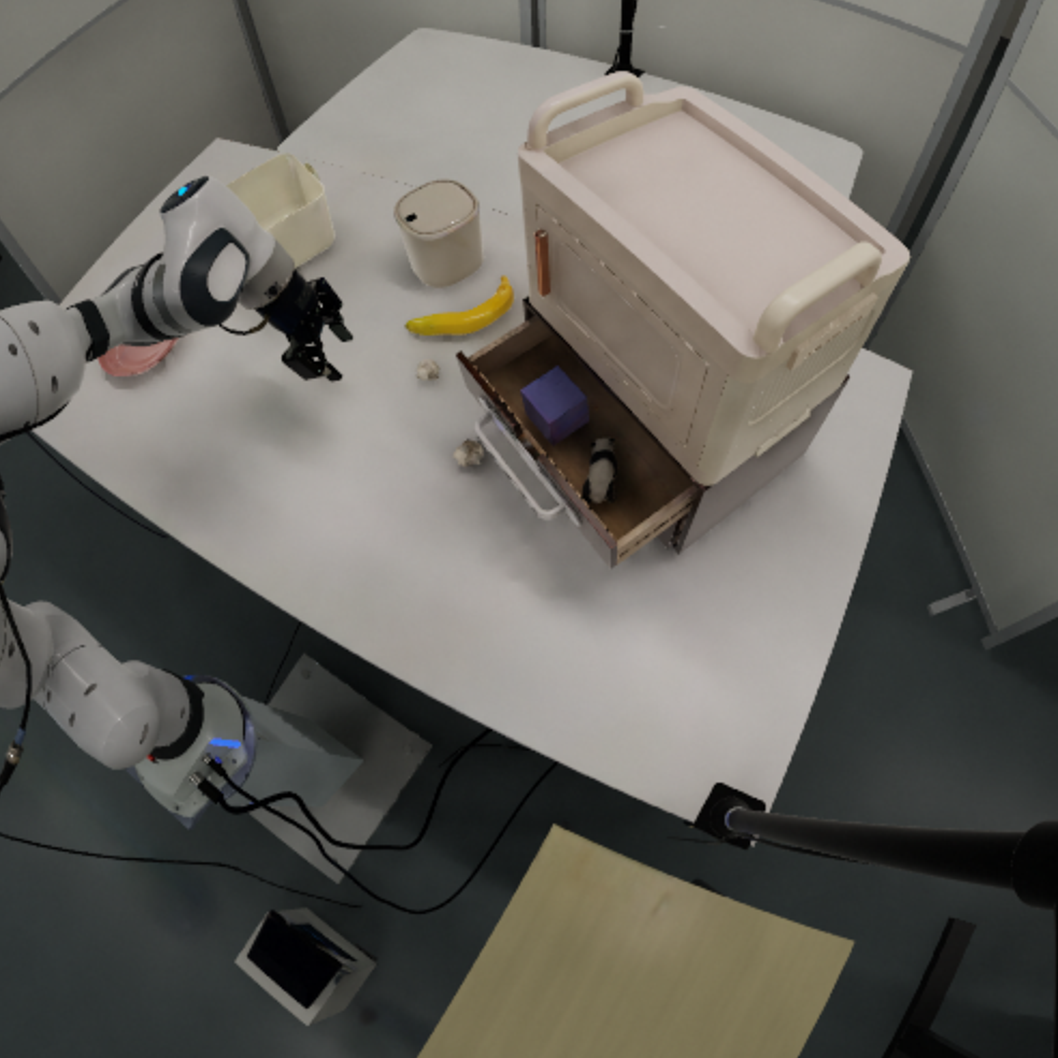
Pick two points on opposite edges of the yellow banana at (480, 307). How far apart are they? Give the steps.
True span ≈ 16.3 cm
Opposite edges: (424, 335), (513, 291)
Span in the image = √((513 - 424)² + (335 - 291)²) = 99 px
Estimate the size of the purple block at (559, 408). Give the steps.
True span ≈ 8.0 cm
Opposite edges: (537, 378), (574, 430)
Span in the image = √((574 - 537)² + (430 - 378)²) = 64 px
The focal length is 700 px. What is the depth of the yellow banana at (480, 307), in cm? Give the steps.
Depth = focal length · true span / span in the image = 700 · 16.3 / 99 = 115.3 cm
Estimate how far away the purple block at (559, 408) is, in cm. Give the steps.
Depth = focal length · true span / span in the image = 700 · 8.0 / 64 = 87.5 cm
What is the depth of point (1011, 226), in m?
1.206
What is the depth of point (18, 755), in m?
0.461
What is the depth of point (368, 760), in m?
1.499
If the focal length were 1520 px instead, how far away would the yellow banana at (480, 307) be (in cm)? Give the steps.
Depth = focal length · true span / span in the image = 1520 · 16.3 / 99 = 250.3 cm
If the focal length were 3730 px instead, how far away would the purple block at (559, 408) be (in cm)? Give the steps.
Depth = focal length · true span / span in the image = 3730 · 8.0 / 64 = 466.2 cm
